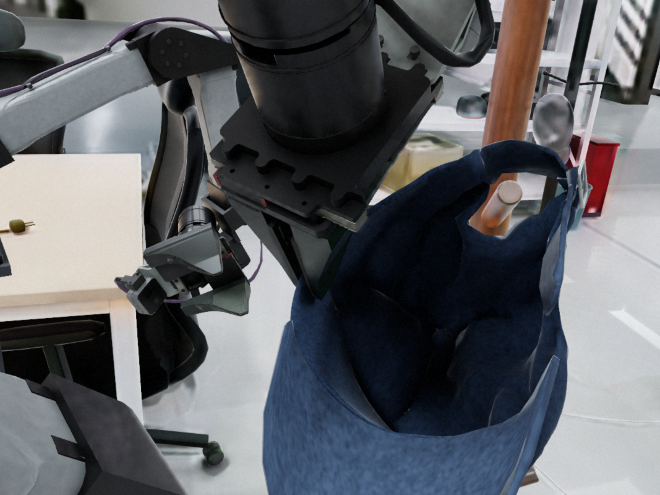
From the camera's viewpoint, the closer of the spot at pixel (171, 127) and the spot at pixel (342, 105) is the spot at pixel (342, 105).
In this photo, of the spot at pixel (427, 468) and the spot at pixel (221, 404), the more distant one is the spot at pixel (221, 404).
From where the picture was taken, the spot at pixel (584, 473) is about 71.9 inches away.
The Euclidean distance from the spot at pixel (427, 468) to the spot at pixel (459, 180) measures 6.1 inches.
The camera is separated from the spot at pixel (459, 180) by 13.5 inches.
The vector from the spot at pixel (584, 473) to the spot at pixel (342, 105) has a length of 75.0 inches.
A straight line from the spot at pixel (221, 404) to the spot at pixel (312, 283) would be 71.0 inches long.
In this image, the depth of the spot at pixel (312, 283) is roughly 12.6 inches.
